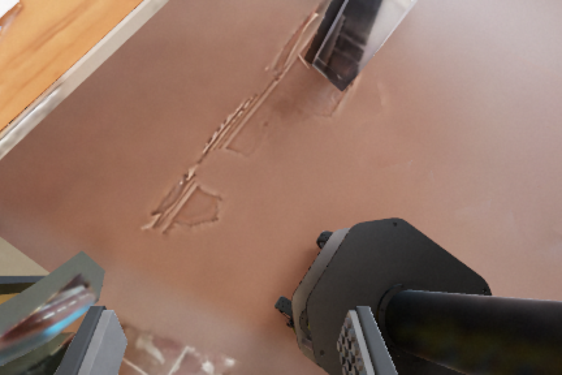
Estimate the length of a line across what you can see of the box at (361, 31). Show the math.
Physical size: about 19.3 cm
Edge pixels: (340, 15), (380, 46)
Size in the image = sqrt((380 - 340)^2 + (46 - 15)^2) = 51 px
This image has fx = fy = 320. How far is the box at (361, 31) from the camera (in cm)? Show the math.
Distance from the camera = focal length * physical size / size in the image = 320 * 19.3 / 51 = 121.1 cm
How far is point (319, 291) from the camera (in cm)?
83.4
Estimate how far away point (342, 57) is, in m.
1.347
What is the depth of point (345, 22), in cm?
122.2
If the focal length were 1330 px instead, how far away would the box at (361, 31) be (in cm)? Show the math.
Distance from the camera = focal length * physical size / size in the image = 1330 * 19.3 / 51 = 503.3 cm
